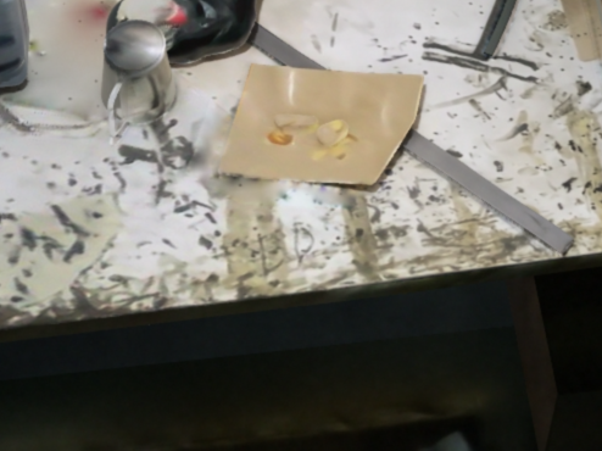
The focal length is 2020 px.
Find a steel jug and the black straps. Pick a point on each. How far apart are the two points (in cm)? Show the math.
Steel jug: at (145, 60), depth: about 261.8 cm
Black straps: at (488, 49), depth: about 272.0 cm
Gap across the image: about 45.5 cm
Depth gap = 272.0 - 261.8 = 10.2 cm
Total distance = sqrt(gap across the image^2 + depth gap^2) = sqrt(45.5^2 + 10.2^2) = 46.6 cm
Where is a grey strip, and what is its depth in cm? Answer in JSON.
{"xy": [472, 178], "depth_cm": 262.1}
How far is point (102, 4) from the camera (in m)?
2.79
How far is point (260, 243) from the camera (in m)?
2.58
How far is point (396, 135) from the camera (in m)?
2.65
